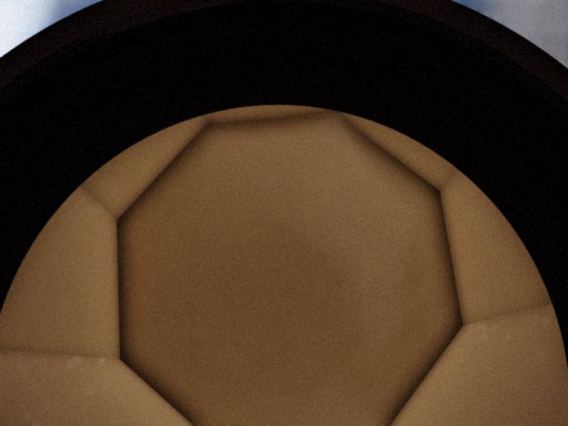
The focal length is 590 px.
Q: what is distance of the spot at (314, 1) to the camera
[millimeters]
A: 17 mm, roughly.
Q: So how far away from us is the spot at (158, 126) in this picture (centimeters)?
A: The depth is 1.8 cm.
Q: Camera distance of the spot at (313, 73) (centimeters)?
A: It's about 1.8 cm away.
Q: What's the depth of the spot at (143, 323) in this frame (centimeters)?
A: It's 4.1 cm away.
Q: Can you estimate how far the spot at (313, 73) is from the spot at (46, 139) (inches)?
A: I'd say 0.3 in.
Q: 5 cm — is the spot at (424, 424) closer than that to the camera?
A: yes
